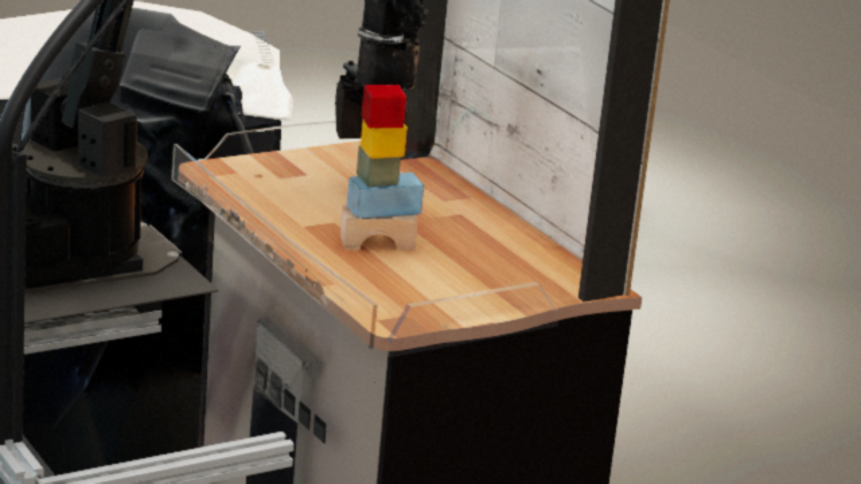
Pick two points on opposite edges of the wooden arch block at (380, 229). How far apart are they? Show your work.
Actual size ≈ 6.7 cm
Opposite edges: (340, 227), (416, 232)
Size in the image = √((416 − 340)² + (232 − 227)²) = 76 px
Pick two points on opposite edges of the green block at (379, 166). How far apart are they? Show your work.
Actual size ≈ 3.8 cm
Opposite edges: (356, 165), (399, 168)
Size in the image = √((399 − 356)² + (168 − 165)²) = 43 px
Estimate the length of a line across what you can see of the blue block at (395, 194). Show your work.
Actual size ≈ 6.6 cm
Opposite edges: (347, 198), (423, 192)
Size in the image = √((423 − 347)² + (198 − 192)²) = 76 px
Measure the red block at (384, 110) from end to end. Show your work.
Actual size ≈ 3.8 cm
Opposite edges: (384, 85), (384, 127)
Size in the image = 127 − 85 = 42 px
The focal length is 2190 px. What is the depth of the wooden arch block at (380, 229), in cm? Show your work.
Depth = focal length × actual size / size in the image = 2190 × 6.7 / 76 = 193.1 cm
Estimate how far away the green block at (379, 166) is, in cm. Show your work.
Depth = focal length × actual size / size in the image = 2190 × 3.8 / 43 = 193.5 cm
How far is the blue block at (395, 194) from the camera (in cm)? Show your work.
Depth = focal length × actual size / size in the image = 2190 × 6.6 / 76 = 190.2 cm
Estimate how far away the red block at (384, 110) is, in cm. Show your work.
Depth = focal length × actual size / size in the image = 2190 × 3.8 / 42 = 198.1 cm
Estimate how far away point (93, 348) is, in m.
2.23
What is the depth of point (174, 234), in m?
2.23
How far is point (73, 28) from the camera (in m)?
1.47
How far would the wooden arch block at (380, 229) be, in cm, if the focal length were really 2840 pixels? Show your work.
Depth = focal length × actual size / size in the image = 2840 × 6.7 / 76 = 250.4 cm
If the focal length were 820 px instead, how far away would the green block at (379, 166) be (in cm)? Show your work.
Depth = focal length × actual size / size in the image = 820 × 3.8 / 43 = 72.5 cm
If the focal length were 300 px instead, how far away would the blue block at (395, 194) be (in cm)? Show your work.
Depth = focal length × actual size / size in the image = 300 × 6.6 / 76 = 26.1 cm
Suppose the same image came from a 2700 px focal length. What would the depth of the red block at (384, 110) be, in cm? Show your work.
Depth = focal length × actual size / size in the image = 2700 × 3.8 / 42 = 244.3 cm
